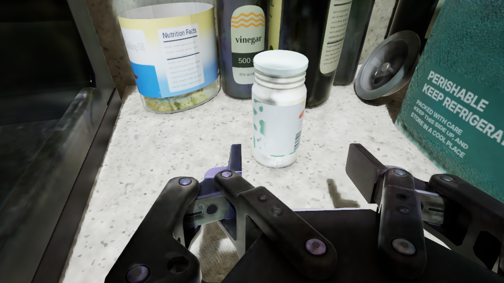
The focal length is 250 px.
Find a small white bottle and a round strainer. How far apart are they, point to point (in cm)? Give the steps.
Small white bottle: at (284, 75), depth: about 18.6 cm
Round strainer: at (370, 84), depth: about 36.5 cm
Difference across the image: about 15.0 cm
Depth difference = 36.5 - 18.6 = 17.9 cm
Distance = sqrt(difference across the image^2 + depth difference^2) = sqrt(15.0^2 + 17.9^2) = 23.4 cm
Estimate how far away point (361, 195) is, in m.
0.22
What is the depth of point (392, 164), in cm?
24.9
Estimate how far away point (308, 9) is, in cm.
25.8
